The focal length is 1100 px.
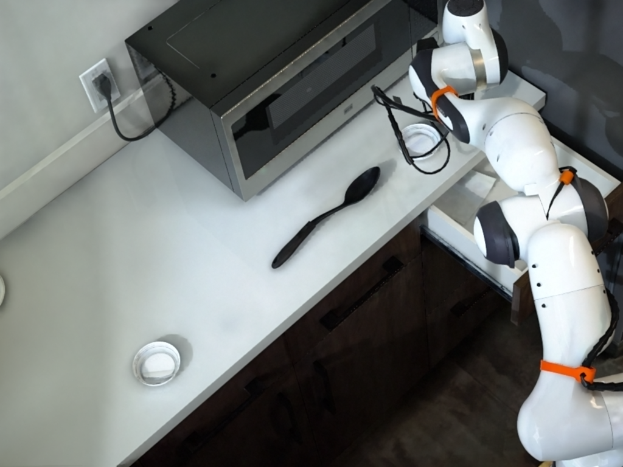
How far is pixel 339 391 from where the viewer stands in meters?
2.561

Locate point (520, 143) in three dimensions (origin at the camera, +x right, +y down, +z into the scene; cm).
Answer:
(33.7, -14.6, 176.4)

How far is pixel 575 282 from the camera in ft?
5.435

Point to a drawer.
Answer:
[461, 320]

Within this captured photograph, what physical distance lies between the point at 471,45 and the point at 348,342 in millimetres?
755

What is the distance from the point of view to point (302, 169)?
7.720ft

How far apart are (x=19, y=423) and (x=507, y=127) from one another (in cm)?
106.9

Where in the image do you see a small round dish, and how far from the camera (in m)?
[159,351], 2.139 m

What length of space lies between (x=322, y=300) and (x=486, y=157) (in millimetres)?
558

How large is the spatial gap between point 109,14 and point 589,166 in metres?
1.058

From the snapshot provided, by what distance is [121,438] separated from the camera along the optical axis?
2044 mm

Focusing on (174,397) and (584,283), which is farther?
(174,397)

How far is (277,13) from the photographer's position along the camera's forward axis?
2.200 metres

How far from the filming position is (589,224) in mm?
1754

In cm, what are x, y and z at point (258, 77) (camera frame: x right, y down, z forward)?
(-10.3, -30.0, 210.9)

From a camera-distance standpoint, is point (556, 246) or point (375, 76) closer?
point (556, 246)

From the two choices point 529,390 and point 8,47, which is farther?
point 529,390

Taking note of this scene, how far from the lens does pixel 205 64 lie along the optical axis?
7.032 feet

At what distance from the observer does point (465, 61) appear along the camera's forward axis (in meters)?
2.006
